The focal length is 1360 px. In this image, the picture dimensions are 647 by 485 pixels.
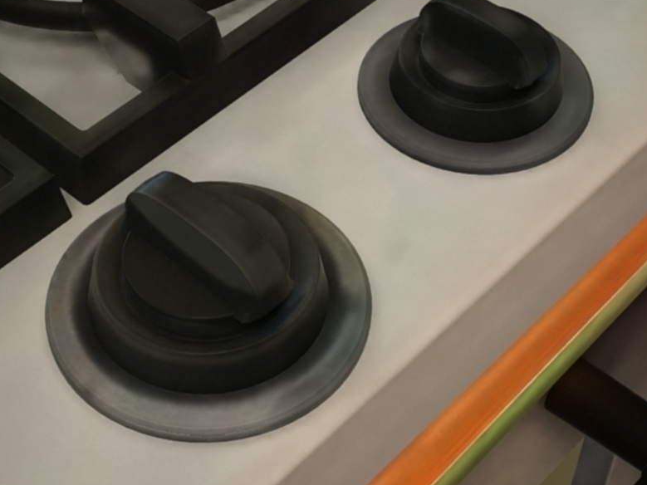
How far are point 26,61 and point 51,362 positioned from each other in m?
0.08

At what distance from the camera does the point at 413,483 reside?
0.24 metres

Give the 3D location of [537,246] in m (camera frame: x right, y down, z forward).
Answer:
(0.041, 0.001, 0.264)

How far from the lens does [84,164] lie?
26.2cm

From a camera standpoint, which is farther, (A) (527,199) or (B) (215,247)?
(A) (527,199)

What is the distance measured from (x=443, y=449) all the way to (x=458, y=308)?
0.086 ft

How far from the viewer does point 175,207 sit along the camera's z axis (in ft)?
0.77

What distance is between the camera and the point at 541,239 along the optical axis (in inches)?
10.44

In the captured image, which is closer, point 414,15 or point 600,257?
point 600,257

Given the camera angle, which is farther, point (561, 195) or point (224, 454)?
point (561, 195)

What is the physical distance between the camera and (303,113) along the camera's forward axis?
0.940 feet

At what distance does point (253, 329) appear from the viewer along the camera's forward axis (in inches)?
9.34

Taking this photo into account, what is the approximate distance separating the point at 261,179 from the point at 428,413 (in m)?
0.06

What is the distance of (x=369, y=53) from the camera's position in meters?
0.30

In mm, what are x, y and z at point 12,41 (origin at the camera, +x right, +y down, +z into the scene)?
(-69, -44, 300)

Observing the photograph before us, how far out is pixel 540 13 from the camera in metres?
0.31

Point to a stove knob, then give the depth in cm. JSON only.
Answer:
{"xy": [443, 89], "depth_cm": 27.9}

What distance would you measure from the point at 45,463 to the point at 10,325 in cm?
3.1
